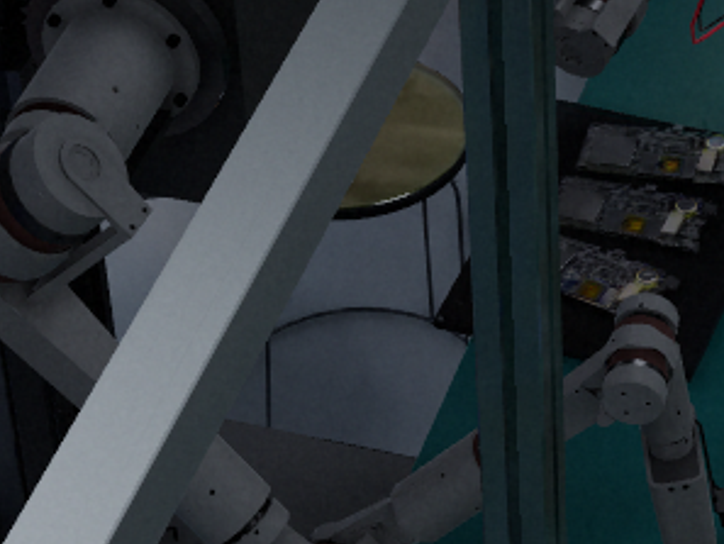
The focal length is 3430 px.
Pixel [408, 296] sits 431 centimetres from the camera.
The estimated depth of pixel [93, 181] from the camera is 248 centimetres.
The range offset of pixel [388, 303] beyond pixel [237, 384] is 288 centimetres.
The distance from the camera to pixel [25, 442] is 318 centimetres.
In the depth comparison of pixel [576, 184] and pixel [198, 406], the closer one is pixel [198, 406].
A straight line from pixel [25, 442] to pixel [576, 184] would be 58 centimetres long.
